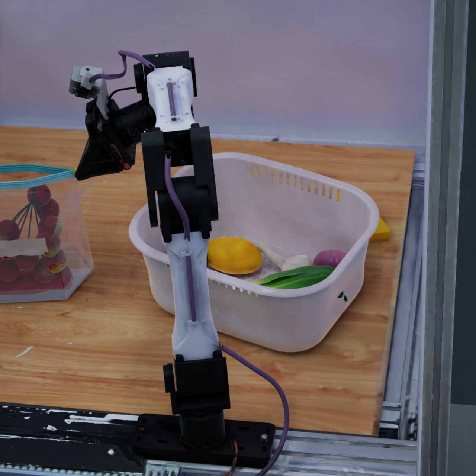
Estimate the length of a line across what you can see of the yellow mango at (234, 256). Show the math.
Actual size ≈ 5.9 cm
Opposite edges: (233, 274), (236, 237)
Size in the image = sqrt((236 - 233)^2 + (274 - 237)^2) = 37 px
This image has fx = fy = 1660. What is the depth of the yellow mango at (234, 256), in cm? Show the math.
Depth = focal length * actual size / size in the image = 1660 * 5.9 / 37 = 264.7 cm
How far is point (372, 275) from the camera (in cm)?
264.2
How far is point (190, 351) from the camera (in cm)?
225.7
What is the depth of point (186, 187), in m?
2.16
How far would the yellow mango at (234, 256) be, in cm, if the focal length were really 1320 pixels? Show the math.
Depth = focal length * actual size / size in the image = 1320 * 5.9 / 37 = 210.5 cm
